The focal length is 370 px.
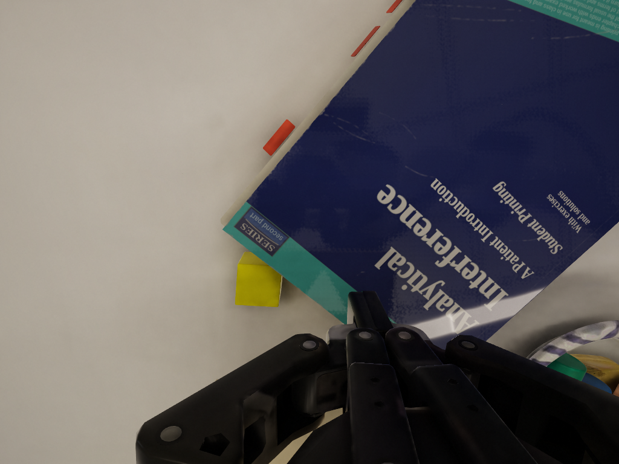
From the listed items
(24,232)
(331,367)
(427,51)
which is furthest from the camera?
(24,232)

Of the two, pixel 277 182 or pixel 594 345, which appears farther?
pixel 594 345

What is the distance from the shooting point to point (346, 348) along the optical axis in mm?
122

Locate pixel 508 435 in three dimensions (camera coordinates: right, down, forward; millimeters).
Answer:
(41, 42, 77)

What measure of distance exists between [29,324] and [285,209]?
22.2 centimetres

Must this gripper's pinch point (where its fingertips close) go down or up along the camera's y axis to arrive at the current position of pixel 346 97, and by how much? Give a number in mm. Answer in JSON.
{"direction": "up", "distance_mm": 108}

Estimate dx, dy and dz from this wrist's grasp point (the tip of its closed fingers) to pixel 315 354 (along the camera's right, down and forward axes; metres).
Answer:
(-0.021, 0.001, -0.058)

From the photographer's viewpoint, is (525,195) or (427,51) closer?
(427,51)

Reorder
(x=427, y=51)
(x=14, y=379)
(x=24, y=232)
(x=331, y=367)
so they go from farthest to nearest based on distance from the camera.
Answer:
(x=14, y=379)
(x=24, y=232)
(x=427, y=51)
(x=331, y=367)

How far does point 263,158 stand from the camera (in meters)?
0.255

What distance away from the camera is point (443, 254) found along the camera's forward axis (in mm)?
231

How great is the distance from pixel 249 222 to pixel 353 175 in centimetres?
6.6

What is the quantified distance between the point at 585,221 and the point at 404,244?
0.112 meters

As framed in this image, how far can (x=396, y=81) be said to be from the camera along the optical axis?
0.658ft

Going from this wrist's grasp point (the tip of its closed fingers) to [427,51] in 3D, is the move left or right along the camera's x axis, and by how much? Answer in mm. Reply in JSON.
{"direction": "right", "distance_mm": 39}

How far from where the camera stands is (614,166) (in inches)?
8.66

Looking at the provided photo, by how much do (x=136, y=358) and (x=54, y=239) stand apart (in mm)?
107

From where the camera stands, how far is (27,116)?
0.798ft

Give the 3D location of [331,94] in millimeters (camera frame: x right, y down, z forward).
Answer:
(12, -76, 206)

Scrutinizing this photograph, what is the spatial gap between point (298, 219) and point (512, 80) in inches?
5.51

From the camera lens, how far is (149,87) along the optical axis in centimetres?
24.1

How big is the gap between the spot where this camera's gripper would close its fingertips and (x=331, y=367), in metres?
0.057

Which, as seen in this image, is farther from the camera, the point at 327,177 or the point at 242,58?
the point at 242,58

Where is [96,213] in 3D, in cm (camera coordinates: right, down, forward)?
(-14.9, -1.3, 26.1)

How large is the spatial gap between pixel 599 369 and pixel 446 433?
11.68 inches

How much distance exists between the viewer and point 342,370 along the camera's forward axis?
0.375 feet

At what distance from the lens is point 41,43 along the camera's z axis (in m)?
0.232
